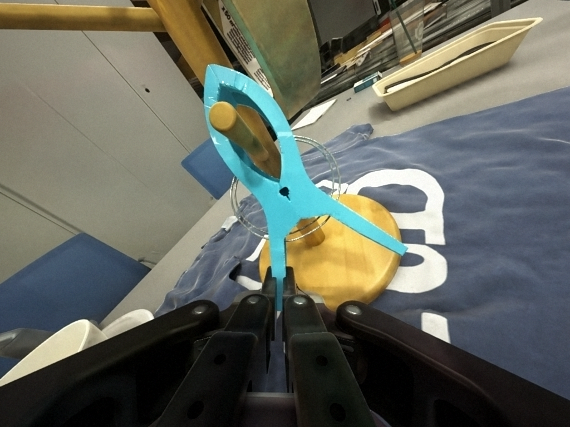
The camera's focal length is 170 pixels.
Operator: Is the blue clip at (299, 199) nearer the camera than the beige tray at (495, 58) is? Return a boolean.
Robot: true
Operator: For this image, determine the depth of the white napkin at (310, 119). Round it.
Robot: about 72 centimetres
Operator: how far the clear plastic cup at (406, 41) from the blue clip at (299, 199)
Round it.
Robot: about 86 centimetres
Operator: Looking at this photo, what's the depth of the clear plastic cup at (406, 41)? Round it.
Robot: about 59 centimetres
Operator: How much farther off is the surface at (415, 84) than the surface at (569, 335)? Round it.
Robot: about 25 centimetres
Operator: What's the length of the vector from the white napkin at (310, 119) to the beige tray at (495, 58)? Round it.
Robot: about 51 centimetres
